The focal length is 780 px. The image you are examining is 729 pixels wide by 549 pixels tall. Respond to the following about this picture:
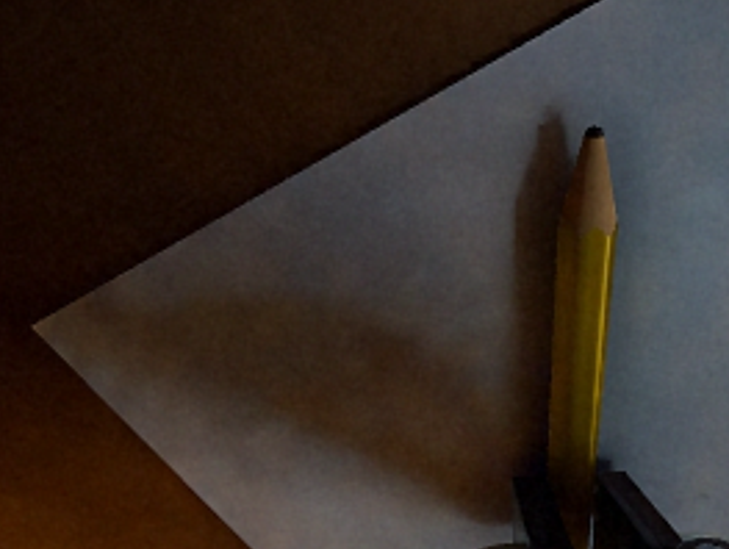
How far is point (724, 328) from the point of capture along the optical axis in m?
0.14

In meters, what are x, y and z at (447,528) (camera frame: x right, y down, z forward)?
(0.019, 0.056, 0.166)

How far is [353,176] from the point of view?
0.442ft

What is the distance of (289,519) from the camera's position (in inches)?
6.53

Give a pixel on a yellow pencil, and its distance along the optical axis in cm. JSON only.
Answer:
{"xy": [589, 303], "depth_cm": 13.4}

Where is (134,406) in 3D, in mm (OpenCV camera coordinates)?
(-44, 26, 155)

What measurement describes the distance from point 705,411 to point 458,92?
0.08m

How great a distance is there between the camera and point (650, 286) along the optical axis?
141 mm

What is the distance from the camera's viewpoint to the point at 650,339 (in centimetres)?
14.6

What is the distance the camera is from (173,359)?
15.0 centimetres

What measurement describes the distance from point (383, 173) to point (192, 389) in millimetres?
56

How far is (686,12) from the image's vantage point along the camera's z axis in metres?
0.12

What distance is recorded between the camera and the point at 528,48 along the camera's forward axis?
0.12 metres

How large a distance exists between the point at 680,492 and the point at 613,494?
0.03 m

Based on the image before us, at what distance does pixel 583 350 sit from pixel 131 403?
86 millimetres
